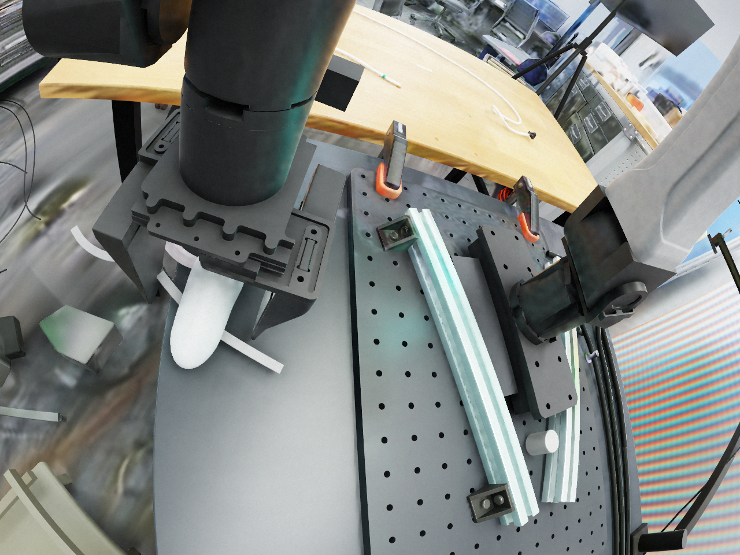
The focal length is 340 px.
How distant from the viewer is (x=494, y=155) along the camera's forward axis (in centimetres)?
54.9

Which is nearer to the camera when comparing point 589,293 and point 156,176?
point 156,176

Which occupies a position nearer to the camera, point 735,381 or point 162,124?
point 162,124

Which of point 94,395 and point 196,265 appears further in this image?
point 94,395

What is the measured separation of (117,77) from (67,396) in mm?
824

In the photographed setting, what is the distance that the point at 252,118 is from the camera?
0.353 ft

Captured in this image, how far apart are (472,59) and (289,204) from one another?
979 millimetres

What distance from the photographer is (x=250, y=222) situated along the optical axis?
5.78 inches

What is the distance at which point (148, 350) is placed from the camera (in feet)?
2.623

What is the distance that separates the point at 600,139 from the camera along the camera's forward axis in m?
1.144

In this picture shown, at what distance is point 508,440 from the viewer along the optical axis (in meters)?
0.247

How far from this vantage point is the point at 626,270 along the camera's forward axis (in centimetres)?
17.9

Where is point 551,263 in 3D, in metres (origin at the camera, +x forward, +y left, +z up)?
(0.441, -0.258, 0.020)

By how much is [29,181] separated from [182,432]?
4.410 feet

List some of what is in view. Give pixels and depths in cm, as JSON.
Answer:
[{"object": "white rope", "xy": [530, 134], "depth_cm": 66.8}, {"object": "hand controller", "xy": [193, 314], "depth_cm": 19.0}]

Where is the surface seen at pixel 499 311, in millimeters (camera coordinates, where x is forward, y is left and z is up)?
(312, -124, -33)

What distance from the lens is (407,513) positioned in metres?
0.207

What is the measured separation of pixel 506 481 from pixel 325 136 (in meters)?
1.565
